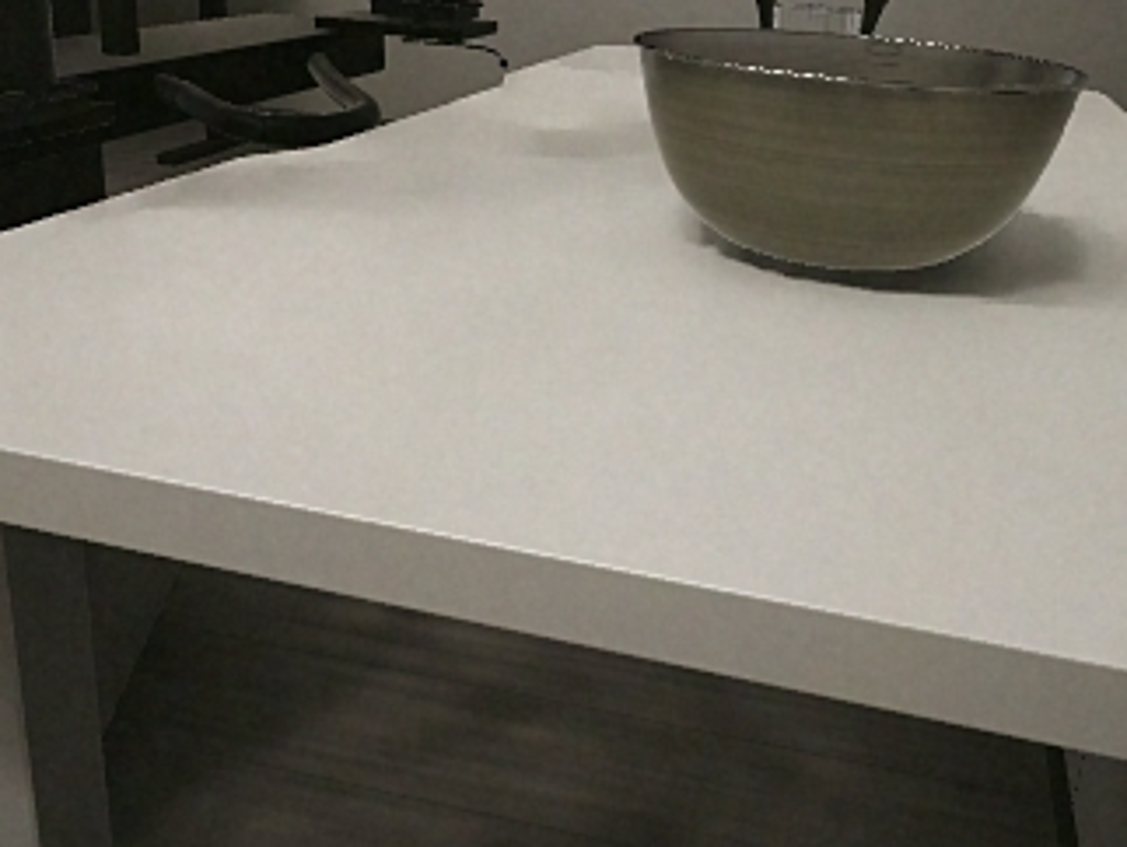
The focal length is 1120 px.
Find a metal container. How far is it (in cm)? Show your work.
Location: (736, 138)
Edge pixels: (655, 135), (1045, 168)
Apparent size = sqrt((1045 - 655)^2 + (168 - 135)^2) = 391 px
Actual size: about 17.7 cm
Distance = focal length * actual size / apparent size = 1120 * 17.7 / 391 = 50.7 cm
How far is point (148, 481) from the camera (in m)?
0.30
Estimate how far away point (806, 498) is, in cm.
31.6
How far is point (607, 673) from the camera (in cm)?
139.1
